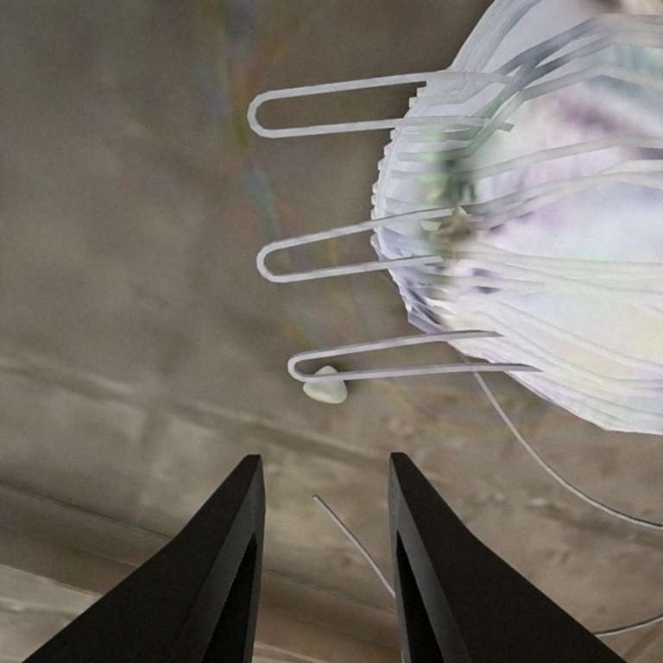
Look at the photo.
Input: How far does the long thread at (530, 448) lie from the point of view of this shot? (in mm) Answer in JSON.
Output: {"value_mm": 142}
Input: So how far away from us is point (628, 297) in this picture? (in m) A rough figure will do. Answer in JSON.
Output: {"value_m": 0.08}
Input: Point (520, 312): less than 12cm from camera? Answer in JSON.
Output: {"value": true}
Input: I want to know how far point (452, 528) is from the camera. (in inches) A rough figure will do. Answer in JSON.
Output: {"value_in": 3}
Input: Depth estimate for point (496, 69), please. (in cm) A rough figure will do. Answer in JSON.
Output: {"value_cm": 7}
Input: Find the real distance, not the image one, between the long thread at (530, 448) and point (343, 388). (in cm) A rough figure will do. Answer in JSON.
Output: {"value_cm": 5}
